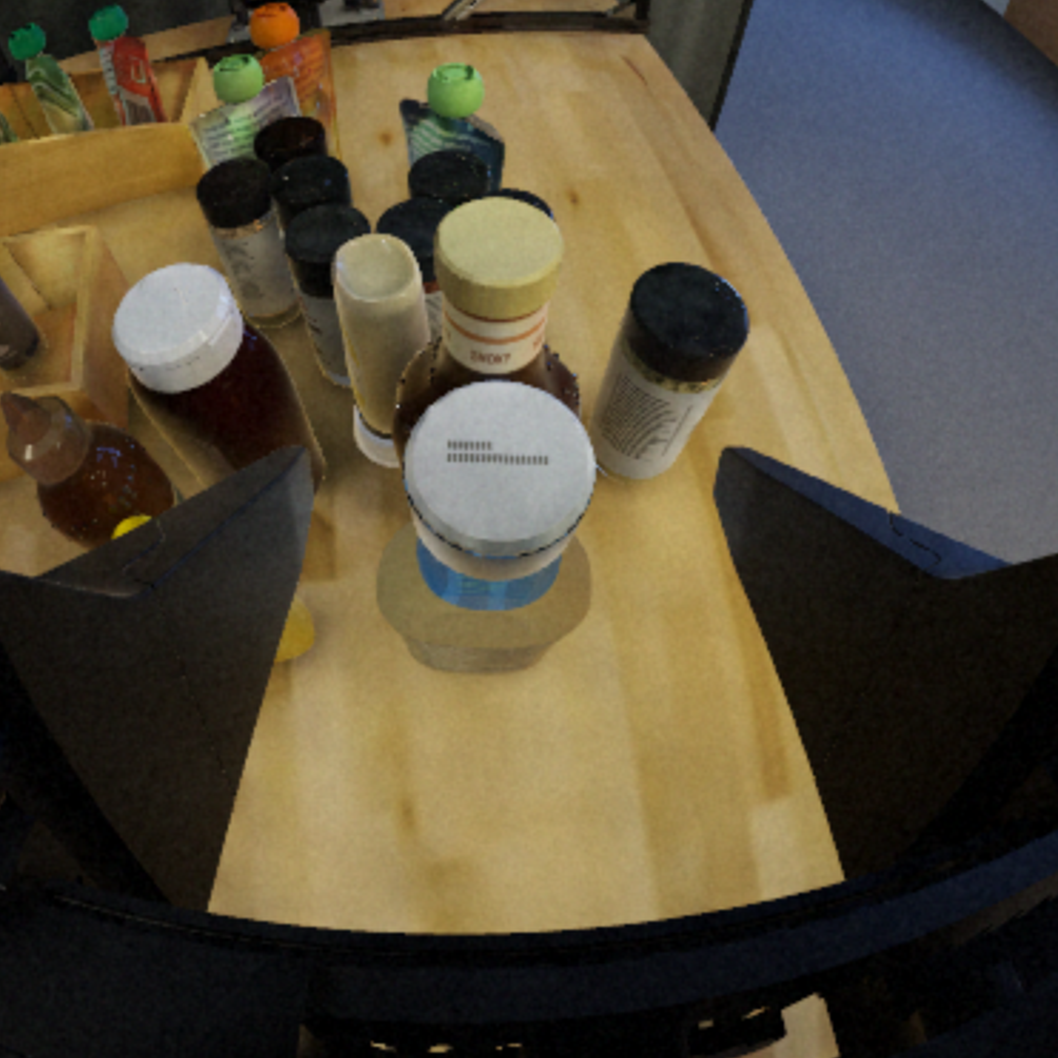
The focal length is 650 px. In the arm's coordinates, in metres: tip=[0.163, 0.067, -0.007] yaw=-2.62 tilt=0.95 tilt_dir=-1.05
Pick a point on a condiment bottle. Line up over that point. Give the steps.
Condiment bottle: pixel (500, 628)
Where the gripper would land: (510, 523)
Gap right in the picture: about 0.003 m
Gap up in the picture: about -0.005 m
Picture right, in the arm's axes = (cos(yaw), sin(yaw)) = (cos(-2.62), sin(-2.62)) = (-0.867, -0.498)
Picture up, in the arm's axes = (-sin(yaw), cos(yaw)) = (0.498, -0.867)
Move = gap right * picture right + gap up * picture up = 0.003 * (-0.867, -0.498) + (-0.005) * (0.498, -0.867) = (-0.005, 0.003) m
New position = tip + move = (0.163, 0.067) + (-0.005, 0.003) = (0.158, 0.070) m
Distance to move = sqrt((-0.005)^2 + 0.003^2) = 0.006 m
Lined up already (within 0.02 m)? 0.006 < 0.02, so yes
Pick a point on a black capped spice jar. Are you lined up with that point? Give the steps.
Black capped spice jar: pixel (657, 423)
Where the gripper would land: (510, 523)
Gap right in the picture: about 0.084 m
Gap up in the picture: about 0.102 m
Picture right, in the arm's axes = (cos(yaw), sin(yaw)) = (cos(-2.62), sin(-2.62)) = (-0.867, -0.498)
Picture up, in the arm's axes = (-sin(yaw), cos(yaw)) = (0.498, -0.867)
Move = gap right * picture right + gap up * picture up = 0.084 * (-0.867, -0.498) + 0.102 * (0.498, -0.867) = (-0.022, -0.130) m
New position = tip + move = (0.163, 0.067) + (-0.022, -0.130) = (0.141, -0.063) m
Distance to move = sqrt((-0.022)^2 + (-0.130)^2) = 0.132 m
Lined up (within 0.02 m)? 0.132 >= 0.02, so no
